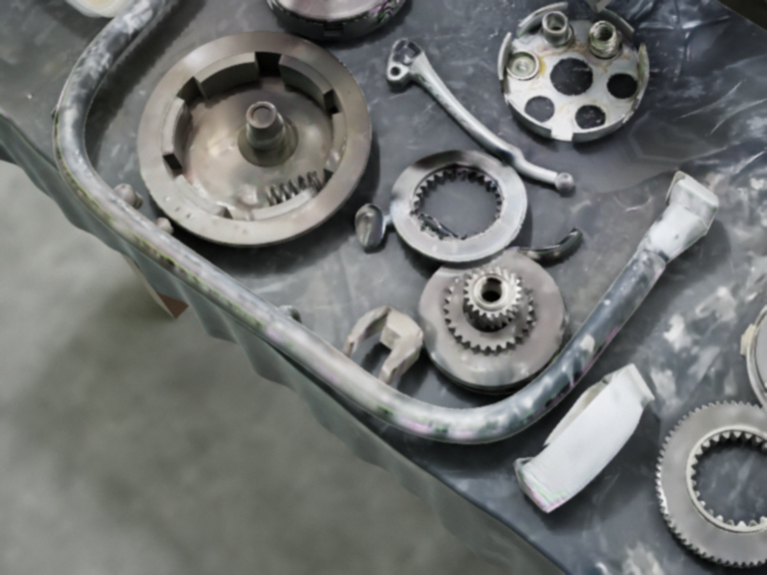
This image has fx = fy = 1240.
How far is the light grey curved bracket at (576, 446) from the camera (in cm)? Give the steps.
True size: about 10.4 cm
Edges: (528, 495), (643, 380)
Size in the image = sqrt((643 - 528)^2 + (495 - 380)^2) = 163 px
Depth = focal length * true size / size in the image = 1240 * 10.4 / 163 = 79.1 cm
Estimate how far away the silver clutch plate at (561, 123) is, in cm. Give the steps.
True size: about 10.8 cm
Edges: (497, 65), (648, 80)
Size in the image = sqrt((648 - 497)^2 + (80 - 65)^2) = 152 px
Depth = focal length * true size / size in the image = 1240 * 10.8 / 152 = 88.1 cm
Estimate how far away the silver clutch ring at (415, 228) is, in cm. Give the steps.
True size: about 9.5 cm
Edges: (389, 206), (527, 206)
Size in the image = 527 - 389 = 138 px
Depth = focal length * true size / size in the image = 1240 * 9.5 / 138 = 85.4 cm
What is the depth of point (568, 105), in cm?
89.6
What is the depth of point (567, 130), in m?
0.890
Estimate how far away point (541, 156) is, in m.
0.887
